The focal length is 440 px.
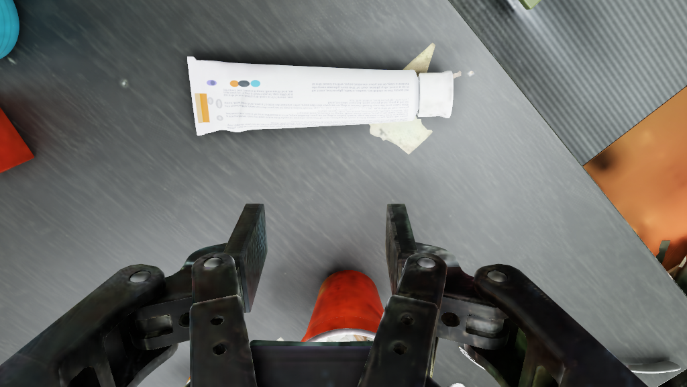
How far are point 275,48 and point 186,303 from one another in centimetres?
21.8

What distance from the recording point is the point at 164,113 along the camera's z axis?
31.2 cm

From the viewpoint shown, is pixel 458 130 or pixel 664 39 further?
pixel 664 39

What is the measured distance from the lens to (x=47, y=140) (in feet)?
1.046

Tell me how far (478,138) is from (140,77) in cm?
24.3

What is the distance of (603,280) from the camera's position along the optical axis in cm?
35.9

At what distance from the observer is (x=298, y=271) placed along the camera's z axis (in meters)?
0.356

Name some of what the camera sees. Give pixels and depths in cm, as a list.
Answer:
- silver utensil (663,368): 37.5 cm
- white tube (291,89): 28.2 cm
- red cup (349,297): 30.7 cm

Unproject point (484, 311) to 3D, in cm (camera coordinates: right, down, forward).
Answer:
(3.8, 3.2, 11.8)

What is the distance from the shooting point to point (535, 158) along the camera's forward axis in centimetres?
32.3

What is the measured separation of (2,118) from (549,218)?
0.406 metres

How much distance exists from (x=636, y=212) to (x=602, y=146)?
21.7 centimetres

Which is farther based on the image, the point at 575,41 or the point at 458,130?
the point at 575,41

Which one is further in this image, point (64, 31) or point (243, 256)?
point (64, 31)

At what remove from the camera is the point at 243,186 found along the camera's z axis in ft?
1.086

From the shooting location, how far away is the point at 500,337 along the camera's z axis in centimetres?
12.1

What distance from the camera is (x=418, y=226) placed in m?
0.342

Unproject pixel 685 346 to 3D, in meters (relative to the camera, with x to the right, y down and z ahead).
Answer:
(0.299, 0.133, 0.382)
